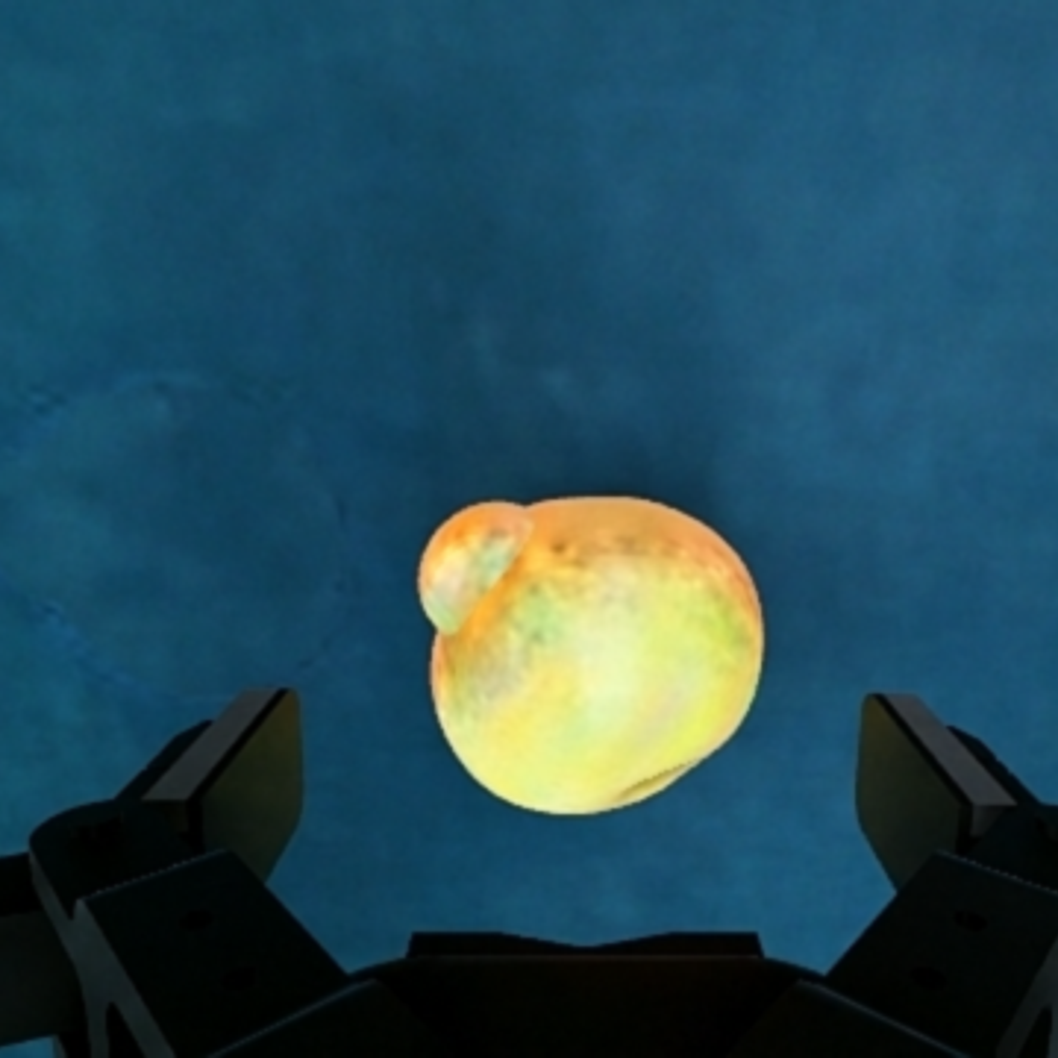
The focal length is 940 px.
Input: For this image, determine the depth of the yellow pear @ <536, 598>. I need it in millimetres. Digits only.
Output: 184
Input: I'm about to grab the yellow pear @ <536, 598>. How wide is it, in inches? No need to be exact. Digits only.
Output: 3
